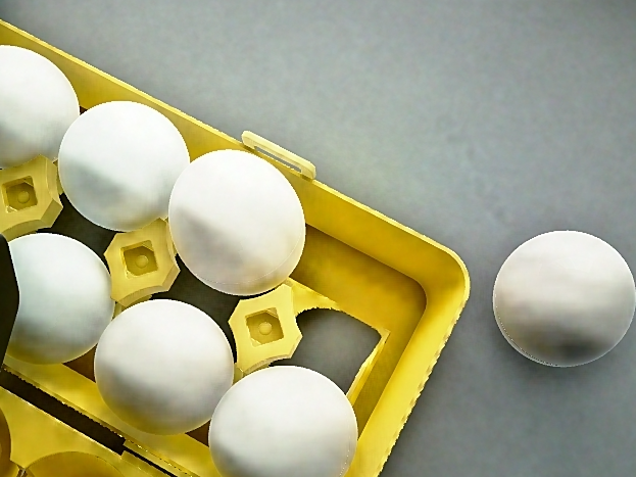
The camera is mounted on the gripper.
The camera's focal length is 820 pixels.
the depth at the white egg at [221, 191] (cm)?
The depth of the white egg at [221, 191] is 22.5cm.
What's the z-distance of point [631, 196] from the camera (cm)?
Relative to the camera, point [631, 196] sits at a depth of 28.1cm.
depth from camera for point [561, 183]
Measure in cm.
Point [561, 183] is at a depth of 28.3cm.
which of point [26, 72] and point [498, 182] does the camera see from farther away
Looking at point [26, 72] and point [498, 182], the one further back is point [498, 182].
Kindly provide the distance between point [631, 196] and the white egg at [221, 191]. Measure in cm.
The vector from point [631, 196] to the white egg at [221, 191] has a length of 14.6cm.
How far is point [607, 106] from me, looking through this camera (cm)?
The camera sees point [607, 106] at a depth of 28.9cm.
